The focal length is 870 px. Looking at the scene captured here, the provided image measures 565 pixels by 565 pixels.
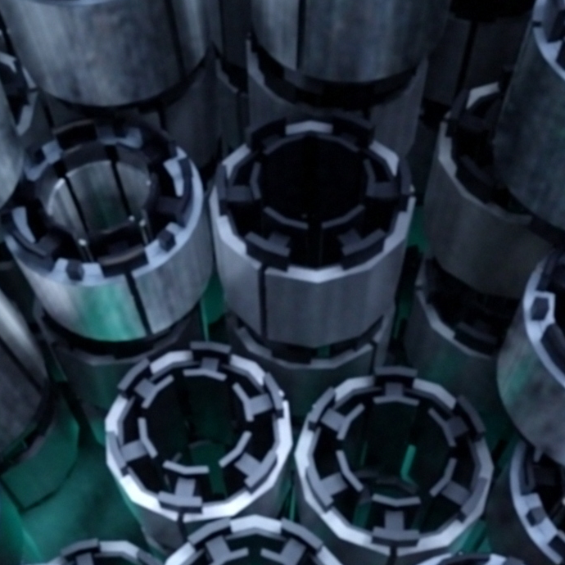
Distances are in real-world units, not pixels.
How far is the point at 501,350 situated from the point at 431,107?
0.070 metres

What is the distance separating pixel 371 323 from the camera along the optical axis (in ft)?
0.565

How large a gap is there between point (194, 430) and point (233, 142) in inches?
3.20

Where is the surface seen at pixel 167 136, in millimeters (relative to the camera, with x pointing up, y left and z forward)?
(27, 21, 162)

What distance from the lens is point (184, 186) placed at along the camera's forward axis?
0.511ft

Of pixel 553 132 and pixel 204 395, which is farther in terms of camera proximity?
pixel 204 395

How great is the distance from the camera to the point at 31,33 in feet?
0.491

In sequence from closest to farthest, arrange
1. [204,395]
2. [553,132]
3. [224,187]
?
[553,132], [224,187], [204,395]

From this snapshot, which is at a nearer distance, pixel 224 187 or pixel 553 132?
pixel 553 132

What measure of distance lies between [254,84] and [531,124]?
62 millimetres

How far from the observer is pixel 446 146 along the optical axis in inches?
6.58

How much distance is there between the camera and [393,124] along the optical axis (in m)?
0.180

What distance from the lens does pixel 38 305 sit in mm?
187

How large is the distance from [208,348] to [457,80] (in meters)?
0.082

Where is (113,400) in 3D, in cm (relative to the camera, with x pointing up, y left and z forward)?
(-2.7, 3.8, 19.4)

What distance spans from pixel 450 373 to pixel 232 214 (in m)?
0.063

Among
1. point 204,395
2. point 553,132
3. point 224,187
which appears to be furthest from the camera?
point 204,395

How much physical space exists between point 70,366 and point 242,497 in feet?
0.164

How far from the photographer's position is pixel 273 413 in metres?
0.174

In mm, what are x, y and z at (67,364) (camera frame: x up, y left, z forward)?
(-18, 46, 186)

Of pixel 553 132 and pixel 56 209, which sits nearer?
pixel 553 132

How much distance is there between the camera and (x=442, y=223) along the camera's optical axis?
6.80 inches

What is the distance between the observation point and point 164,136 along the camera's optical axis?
162 mm
